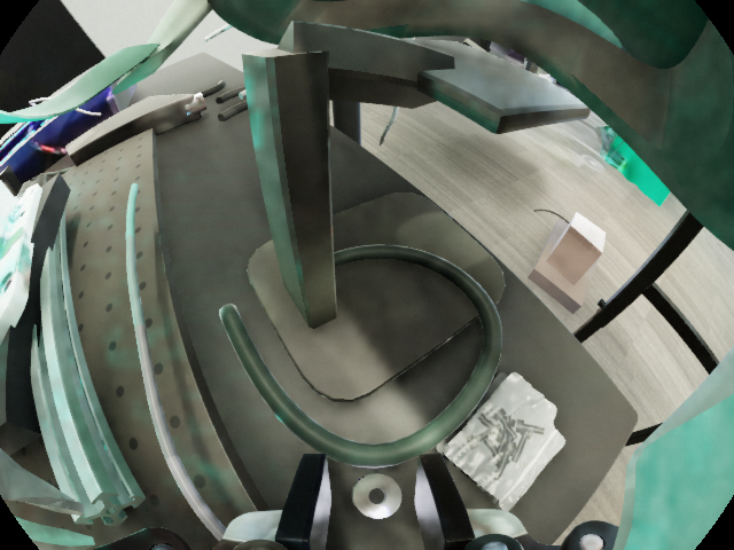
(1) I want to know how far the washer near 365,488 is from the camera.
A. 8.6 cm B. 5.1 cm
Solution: A. 8.6 cm
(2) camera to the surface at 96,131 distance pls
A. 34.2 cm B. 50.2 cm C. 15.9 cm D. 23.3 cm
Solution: D. 23.3 cm
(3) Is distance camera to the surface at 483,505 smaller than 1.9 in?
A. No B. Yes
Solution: A. No
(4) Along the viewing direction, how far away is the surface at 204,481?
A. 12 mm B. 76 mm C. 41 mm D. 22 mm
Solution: B. 76 mm
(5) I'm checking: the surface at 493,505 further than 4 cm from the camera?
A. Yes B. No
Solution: A. Yes
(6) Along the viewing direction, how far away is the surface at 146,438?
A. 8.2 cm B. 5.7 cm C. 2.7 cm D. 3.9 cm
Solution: A. 8.2 cm
